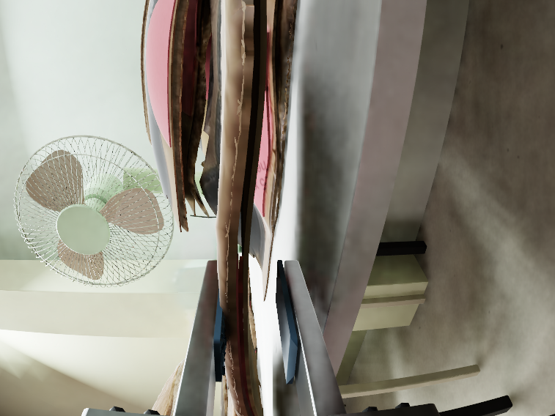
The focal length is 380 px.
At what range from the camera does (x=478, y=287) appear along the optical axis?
105.9 cm

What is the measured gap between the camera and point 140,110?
1082 millimetres

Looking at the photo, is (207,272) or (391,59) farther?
(207,272)

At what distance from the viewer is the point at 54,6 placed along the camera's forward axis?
0.86 m

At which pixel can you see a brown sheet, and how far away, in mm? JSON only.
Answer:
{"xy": [237, 137], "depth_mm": 95}

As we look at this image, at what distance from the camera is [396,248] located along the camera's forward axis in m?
1.38

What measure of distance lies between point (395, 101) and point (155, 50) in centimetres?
26.4

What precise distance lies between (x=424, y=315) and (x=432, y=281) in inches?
5.92

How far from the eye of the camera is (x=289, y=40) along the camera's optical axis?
0.18m

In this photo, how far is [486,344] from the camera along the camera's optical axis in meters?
0.99

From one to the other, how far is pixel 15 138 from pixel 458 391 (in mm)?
1718

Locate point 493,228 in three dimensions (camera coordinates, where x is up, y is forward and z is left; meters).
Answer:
(-0.051, 0.994, -0.629)

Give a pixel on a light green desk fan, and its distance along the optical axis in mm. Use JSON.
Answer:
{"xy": [101, 198], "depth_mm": 912}

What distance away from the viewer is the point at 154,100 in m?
0.33

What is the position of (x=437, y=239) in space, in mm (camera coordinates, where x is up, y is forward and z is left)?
(-109, 1325, -588)

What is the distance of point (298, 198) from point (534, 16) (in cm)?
96.8

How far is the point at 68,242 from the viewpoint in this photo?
0.83 m

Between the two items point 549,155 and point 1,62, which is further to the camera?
point 1,62

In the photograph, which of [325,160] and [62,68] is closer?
[325,160]
